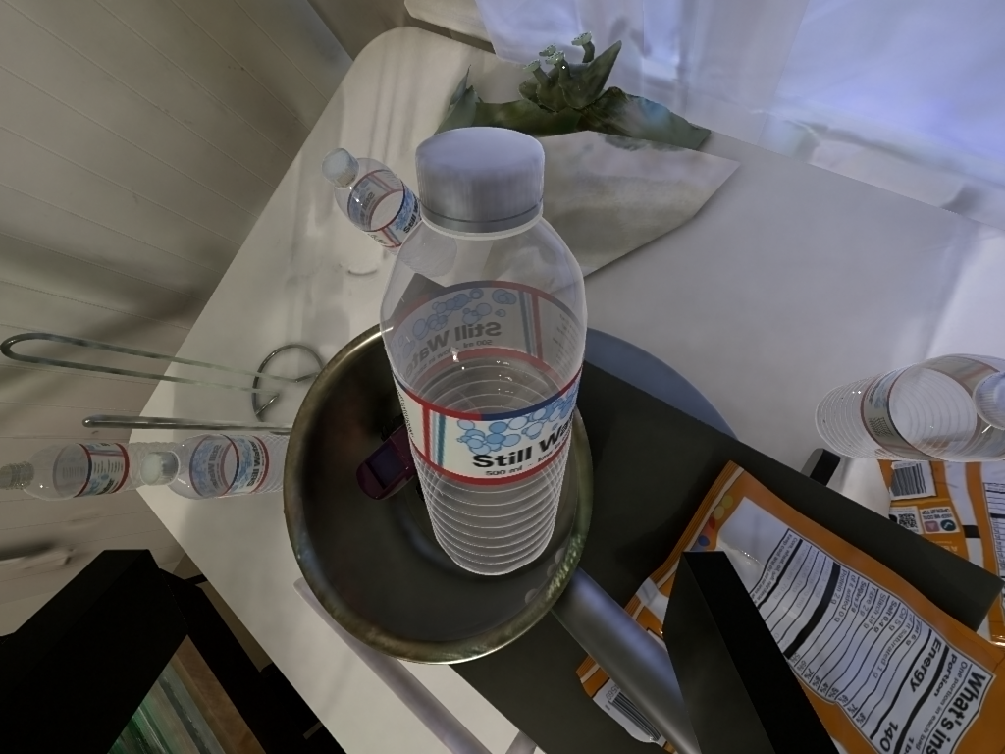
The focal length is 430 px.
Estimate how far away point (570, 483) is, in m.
0.247
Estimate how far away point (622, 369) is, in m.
0.308
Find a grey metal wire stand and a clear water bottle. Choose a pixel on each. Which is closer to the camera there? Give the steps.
Grey metal wire stand: pixel (236, 425), depth ≈ 47.0 cm
Clear water bottle: pixel (474, 297), depth ≈ 10.1 cm
Comparison: 10.1 < 47.0
Answer: clear water bottle
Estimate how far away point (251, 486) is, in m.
0.448
